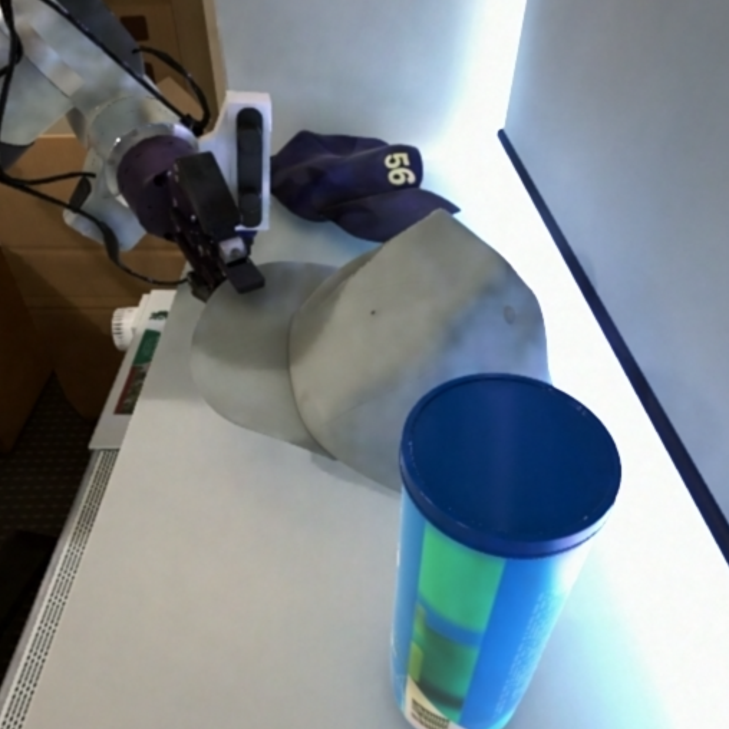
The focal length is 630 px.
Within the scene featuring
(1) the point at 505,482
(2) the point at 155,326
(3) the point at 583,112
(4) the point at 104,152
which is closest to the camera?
(1) the point at 505,482

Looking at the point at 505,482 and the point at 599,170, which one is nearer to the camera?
the point at 505,482

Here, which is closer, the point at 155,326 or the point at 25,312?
the point at 155,326

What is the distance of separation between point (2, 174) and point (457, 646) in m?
0.45

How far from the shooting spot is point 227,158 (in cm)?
57.3

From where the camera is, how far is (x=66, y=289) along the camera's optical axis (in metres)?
1.32

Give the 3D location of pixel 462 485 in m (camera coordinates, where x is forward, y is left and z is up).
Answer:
(0.213, -0.033, -0.041)

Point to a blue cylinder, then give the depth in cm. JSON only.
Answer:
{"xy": [497, 452], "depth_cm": 22.4}

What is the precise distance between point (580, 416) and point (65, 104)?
0.51 meters

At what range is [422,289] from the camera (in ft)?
1.24

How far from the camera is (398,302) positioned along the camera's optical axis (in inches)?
14.89

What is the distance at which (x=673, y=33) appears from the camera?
0.44 metres

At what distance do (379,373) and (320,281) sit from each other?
0.478 feet

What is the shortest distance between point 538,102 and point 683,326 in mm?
387

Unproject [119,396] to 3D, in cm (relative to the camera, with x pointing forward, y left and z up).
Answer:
(77.5, 29.5, -3.9)

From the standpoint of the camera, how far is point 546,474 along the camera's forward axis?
217 mm

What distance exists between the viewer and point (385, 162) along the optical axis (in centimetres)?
74.4

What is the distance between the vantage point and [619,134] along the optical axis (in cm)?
52.2
